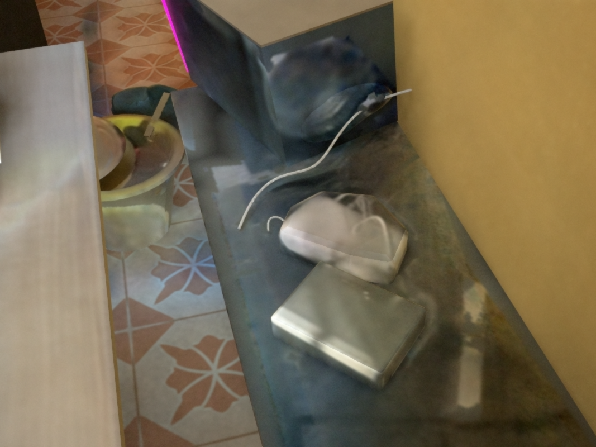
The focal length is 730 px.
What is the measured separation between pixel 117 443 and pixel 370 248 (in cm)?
59.9

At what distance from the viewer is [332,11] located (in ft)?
3.646

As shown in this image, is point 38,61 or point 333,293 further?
point 333,293

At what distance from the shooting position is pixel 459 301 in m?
1.005

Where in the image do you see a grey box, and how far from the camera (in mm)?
[350, 341], 912 mm

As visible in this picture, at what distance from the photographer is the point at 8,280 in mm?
592

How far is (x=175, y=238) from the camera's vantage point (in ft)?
5.644

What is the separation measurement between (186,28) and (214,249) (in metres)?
0.441

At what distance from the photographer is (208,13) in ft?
3.783

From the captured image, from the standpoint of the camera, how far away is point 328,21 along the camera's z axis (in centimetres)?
108.7

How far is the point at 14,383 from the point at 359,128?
87.8 cm

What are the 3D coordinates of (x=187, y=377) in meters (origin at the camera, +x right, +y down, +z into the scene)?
(-0.213, 0.298, 1.422)

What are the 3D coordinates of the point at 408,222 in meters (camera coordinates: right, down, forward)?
(0.170, -0.002, 1.131)

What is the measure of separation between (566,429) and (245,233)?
20.76 inches

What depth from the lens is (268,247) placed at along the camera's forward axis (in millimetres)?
1099

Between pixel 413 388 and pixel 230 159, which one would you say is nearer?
pixel 413 388

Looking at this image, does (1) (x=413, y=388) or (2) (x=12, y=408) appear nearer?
(2) (x=12, y=408)

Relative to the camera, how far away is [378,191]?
1188 mm
